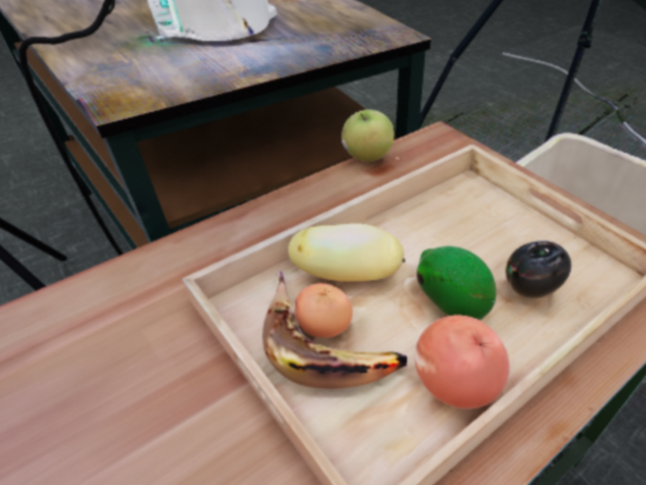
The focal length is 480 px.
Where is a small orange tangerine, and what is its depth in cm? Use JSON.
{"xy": [327, 317], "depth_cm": 42.9}
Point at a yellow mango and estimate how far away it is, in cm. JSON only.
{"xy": [353, 242], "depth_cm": 47.5}
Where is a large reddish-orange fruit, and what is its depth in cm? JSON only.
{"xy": [462, 353], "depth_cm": 36.9}
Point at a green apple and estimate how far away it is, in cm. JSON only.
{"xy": [365, 140], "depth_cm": 63.1}
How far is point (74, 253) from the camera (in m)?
1.223
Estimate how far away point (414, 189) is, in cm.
60.9
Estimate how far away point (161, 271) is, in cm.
52.0
